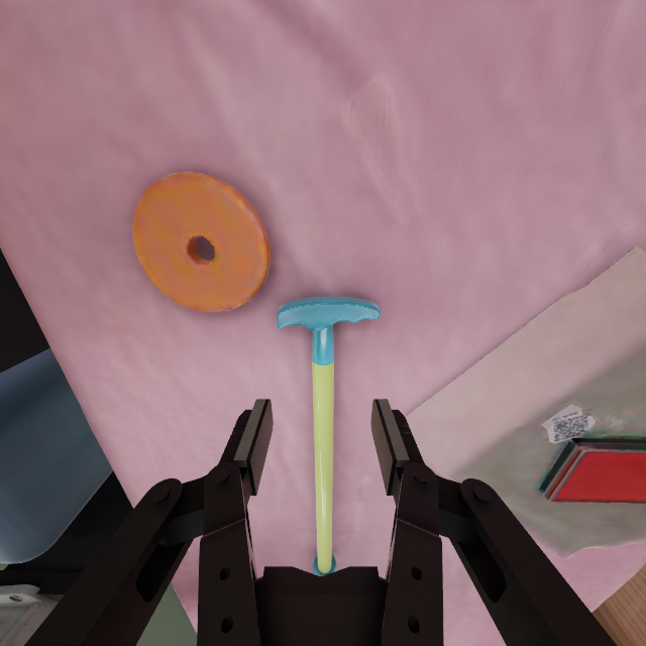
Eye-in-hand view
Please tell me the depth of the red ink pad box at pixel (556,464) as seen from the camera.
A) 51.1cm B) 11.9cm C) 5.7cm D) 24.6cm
D
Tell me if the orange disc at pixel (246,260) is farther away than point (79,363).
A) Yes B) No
B
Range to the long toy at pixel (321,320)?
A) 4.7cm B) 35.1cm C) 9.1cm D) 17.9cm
D
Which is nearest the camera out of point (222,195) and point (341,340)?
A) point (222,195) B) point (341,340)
A
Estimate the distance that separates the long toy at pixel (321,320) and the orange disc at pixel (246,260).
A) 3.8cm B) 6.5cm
B
